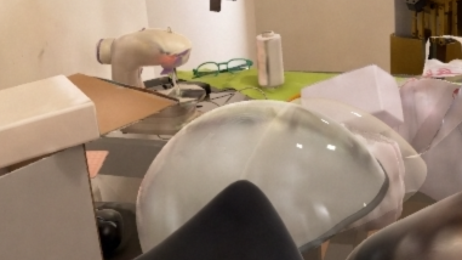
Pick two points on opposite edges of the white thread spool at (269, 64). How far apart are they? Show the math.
True size: about 11.9 cm
Edge pixels: (267, 31), (271, 88)
Size in the image = sqrt((271 - 267)^2 + (88 - 31)^2) = 57 px
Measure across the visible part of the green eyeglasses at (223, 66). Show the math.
True size: about 13.9 cm
Edge pixels: (192, 71), (253, 63)
Size in the image = sqrt((253 - 192)^2 + (71 - 63)^2) = 62 px
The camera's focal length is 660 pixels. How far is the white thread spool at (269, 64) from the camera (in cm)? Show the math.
Depth = focal length * true size / size in the image = 660 * 11.9 / 57 = 137.8 cm
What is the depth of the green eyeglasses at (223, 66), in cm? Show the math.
Depth = focal length * true size / size in the image = 660 * 13.9 / 62 = 148.0 cm
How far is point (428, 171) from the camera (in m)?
0.900
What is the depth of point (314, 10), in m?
3.114
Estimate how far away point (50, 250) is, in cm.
69.4
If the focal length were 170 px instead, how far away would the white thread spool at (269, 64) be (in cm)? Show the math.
Depth = focal length * true size / size in the image = 170 * 11.9 / 57 = 35.5 cm
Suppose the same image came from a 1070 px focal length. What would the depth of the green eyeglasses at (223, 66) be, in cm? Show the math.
Depth = focal length * true size / size in the image = 1070 * 13.9 / 62 = 239.9 cm
